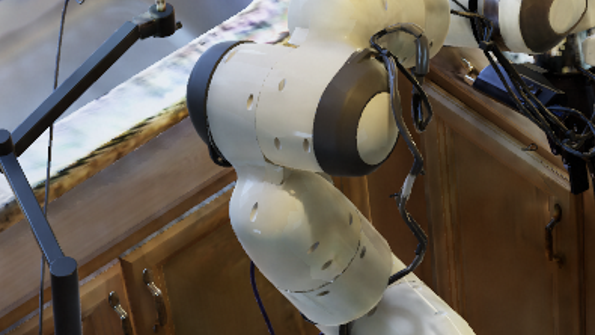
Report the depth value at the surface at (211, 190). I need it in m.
3.18 m.
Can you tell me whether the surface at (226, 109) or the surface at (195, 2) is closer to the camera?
The surface at (226, 109).
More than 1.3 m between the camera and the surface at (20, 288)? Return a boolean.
True
